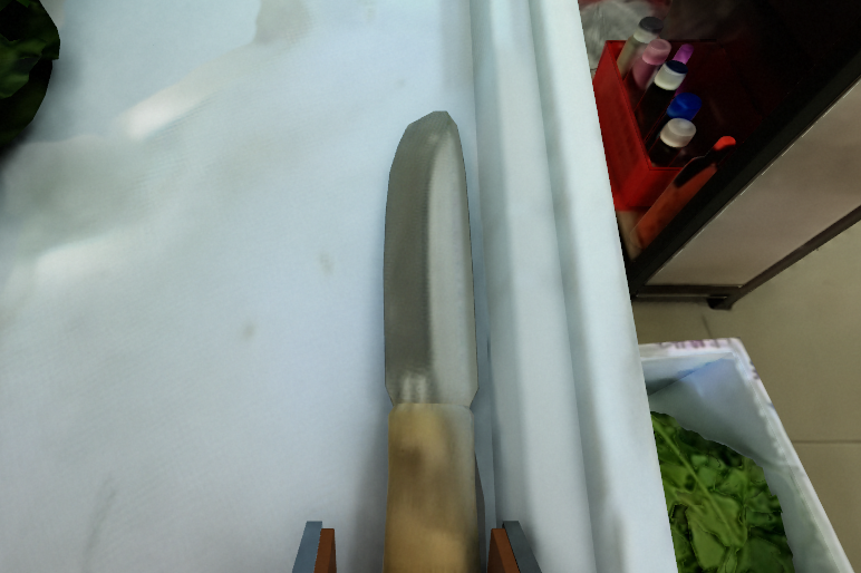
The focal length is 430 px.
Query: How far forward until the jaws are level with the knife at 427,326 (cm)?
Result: 4.8
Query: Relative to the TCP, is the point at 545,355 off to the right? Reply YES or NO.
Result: YES
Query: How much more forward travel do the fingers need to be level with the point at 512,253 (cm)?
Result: 5.1
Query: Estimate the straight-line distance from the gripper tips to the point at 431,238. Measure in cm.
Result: 9.6
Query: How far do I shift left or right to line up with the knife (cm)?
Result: 0.7 to the right
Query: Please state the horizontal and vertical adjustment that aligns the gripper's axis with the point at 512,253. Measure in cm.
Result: 3.3 to the right, 6.3 up
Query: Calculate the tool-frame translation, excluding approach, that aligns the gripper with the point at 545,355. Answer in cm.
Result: 3.9 to the right, 3.8 up
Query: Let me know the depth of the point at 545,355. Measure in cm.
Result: 11.9
